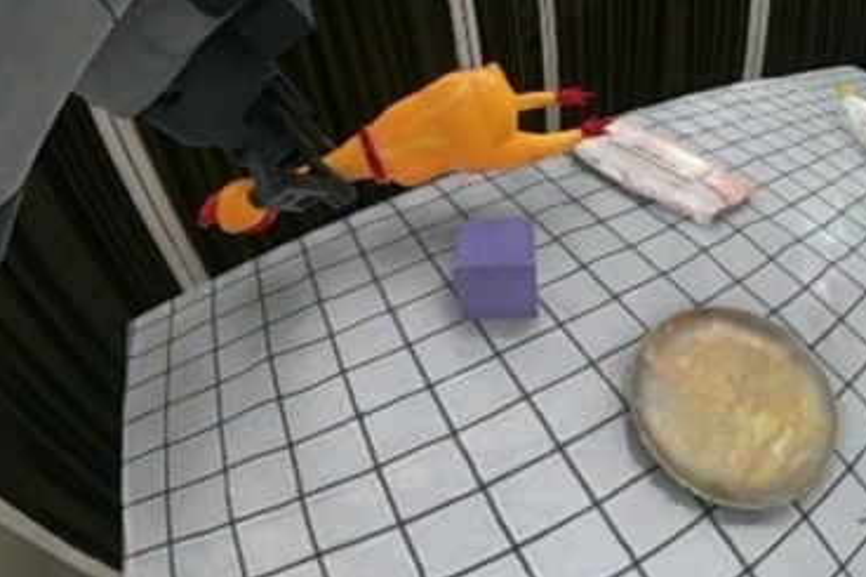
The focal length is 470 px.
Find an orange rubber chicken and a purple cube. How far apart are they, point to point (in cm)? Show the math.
Orange rubber chicken: pixel (429, 147), depth ≈ 30.1 cm
Purple cube: pixel (509, 290), depth ≈ 28.5 cm
Offset across the image ≈ 11.0 cm
Depth offset = 30.1 - 28.5 = 1.6 cm
Straight-line distance = sqrt(offset across the image^2 + depth offset^2) = sqrt(11.0^2 + 1.6^2) = 11.1 cm
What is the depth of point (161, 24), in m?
0.149
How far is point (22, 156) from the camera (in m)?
0.091
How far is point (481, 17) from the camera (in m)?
0.598
